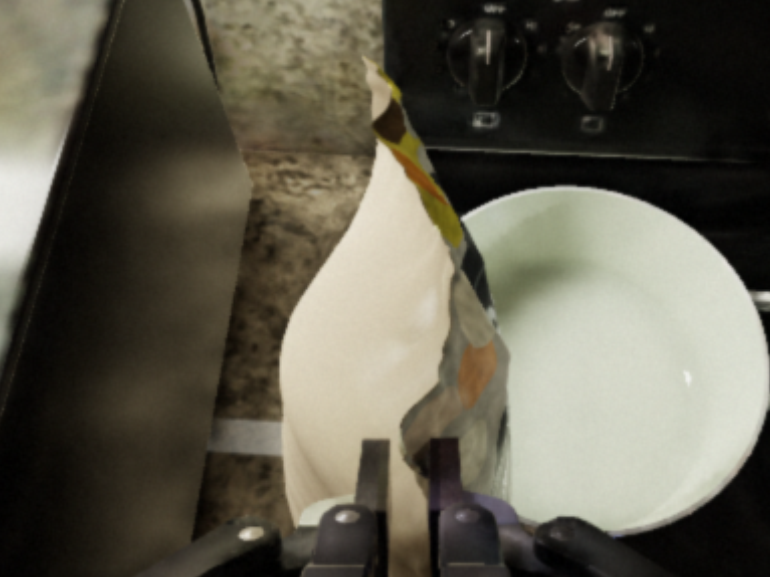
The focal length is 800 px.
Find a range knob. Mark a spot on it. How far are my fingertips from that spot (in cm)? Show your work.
Where the fingertips would meet: at (410, 471), depth ≈ 20.9 cm
Range knob: at (600, 77), depth ≈ 48.6 cm
Ahead = object depth - fingertip depth = 48.6 - 20.9 = 27.7 cm
Right of the fingertips ≈ 11.2 cm
Down from the fingertips ≈ -17.3 cm
Distance = √(ahead² + right² + down²) = √(27.7² + 11.2² + (-17.3)²) = 34.5 cm
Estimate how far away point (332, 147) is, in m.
0.807
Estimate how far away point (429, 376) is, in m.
0.256
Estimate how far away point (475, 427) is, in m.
0.229
